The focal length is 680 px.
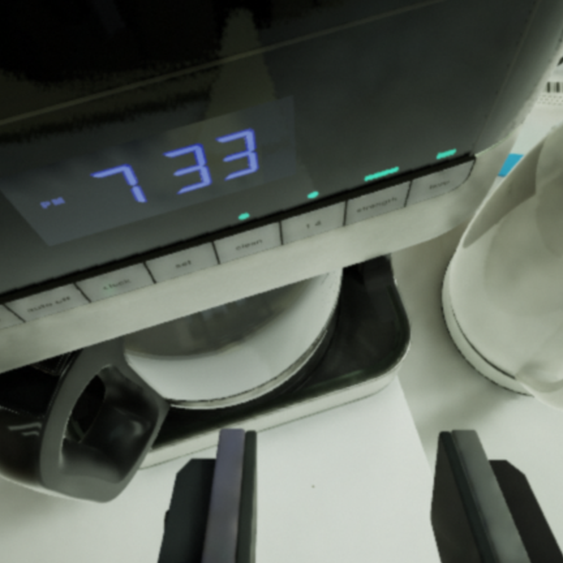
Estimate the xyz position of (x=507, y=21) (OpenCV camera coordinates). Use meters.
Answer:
(0.039, -0.044, 0.119)

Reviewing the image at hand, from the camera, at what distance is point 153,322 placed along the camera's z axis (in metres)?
0.194

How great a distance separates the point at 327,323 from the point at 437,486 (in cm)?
22.3

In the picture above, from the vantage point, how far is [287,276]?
7.61 inches

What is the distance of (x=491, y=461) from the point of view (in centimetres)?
11.9

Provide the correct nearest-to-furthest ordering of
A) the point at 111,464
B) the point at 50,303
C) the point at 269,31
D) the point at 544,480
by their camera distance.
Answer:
the point at 269,31
the point at 50,303
the point at 111,464
the point at 544,480

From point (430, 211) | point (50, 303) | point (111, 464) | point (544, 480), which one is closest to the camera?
point (50, 303)

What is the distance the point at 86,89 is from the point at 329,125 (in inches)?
1.84

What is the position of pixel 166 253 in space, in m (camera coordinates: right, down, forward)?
(-0.026, -0.006, 0.156)

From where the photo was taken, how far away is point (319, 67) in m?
0.115

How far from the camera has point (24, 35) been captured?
0.298ft

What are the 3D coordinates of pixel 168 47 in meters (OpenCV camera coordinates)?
(-0.016, -0.033, 0.101)

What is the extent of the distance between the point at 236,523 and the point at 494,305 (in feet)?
1.291

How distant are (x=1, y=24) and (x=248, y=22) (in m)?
0.033

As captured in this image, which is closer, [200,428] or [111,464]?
[111,464]

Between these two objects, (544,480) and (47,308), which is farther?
(544,480)

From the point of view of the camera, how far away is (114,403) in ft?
1.098

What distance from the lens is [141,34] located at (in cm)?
9.7

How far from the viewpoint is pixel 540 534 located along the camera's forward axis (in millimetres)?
101

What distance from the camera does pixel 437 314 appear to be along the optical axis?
1.870 ft

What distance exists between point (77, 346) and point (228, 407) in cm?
18.6

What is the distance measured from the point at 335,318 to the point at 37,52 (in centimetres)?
30.4

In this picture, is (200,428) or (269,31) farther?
(200,428)
